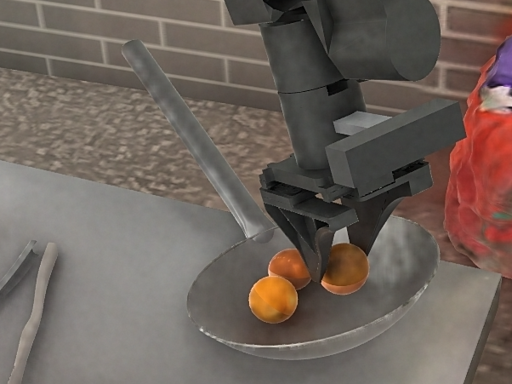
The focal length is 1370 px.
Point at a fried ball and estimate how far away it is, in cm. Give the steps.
Position in the image: (348, 272)
Edge pixels: (340, 294), (354, 245)
Size in the image = √((354 − 340)² + (294 − 245)²) = 51 px
True size ≈ 3.8 cm
Depth = focal length × true size / size in the image = 1370 × 3.8 / 51 = 102.1 cm
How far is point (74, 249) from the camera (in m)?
1.14
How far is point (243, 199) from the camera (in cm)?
113.2
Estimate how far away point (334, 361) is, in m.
1.04
